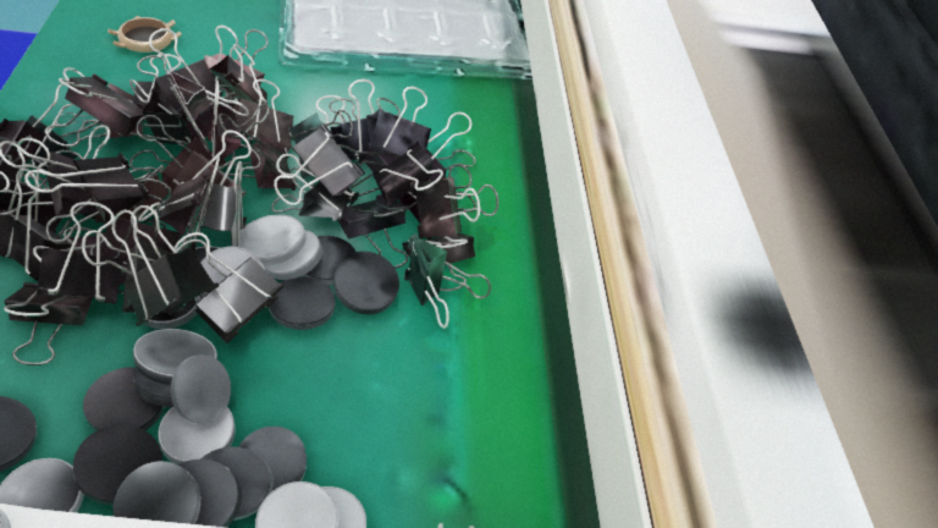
Let's figure out how wide the disc at pixel (202, 373) is. Use a full sentence.

Edge to edge, the disc at pixel (202, 373) spans 1.2 inches.

